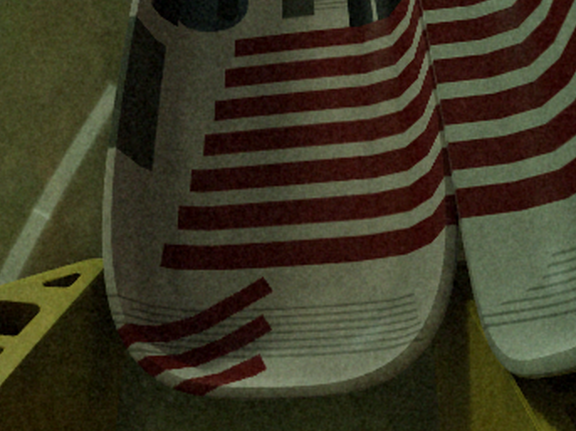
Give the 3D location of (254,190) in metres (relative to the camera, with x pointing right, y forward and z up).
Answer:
(-0.007, 0.108, 0.005)

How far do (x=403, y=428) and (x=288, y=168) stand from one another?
0.068 metres

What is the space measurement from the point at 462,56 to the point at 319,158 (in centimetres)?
3.5

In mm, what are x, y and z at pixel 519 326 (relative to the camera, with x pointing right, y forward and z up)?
(29, 64, -15)

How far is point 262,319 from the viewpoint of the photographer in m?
0.098

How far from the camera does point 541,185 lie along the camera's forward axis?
75 mm

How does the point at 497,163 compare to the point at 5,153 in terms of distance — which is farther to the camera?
the point at 5,153

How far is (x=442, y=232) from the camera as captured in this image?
0.273 ft

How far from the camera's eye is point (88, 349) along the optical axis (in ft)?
0.274

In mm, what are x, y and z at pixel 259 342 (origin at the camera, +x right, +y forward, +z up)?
(-5, 96, -23)

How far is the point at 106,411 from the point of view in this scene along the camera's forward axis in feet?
0.295

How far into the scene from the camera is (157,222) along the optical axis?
0.104 metres

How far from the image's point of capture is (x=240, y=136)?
11.3 centimetres

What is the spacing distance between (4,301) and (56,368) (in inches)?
0.63

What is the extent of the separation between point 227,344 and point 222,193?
0.101ft

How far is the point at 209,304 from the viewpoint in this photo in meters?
0.100

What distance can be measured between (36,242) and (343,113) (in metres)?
0.078

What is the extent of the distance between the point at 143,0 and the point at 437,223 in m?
0.078

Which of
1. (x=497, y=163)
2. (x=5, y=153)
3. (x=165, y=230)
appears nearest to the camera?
(x=497, y=163)

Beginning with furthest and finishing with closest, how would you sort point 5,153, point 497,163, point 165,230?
point 5,153
point 165,230
point 497,163

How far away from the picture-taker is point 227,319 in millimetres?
99
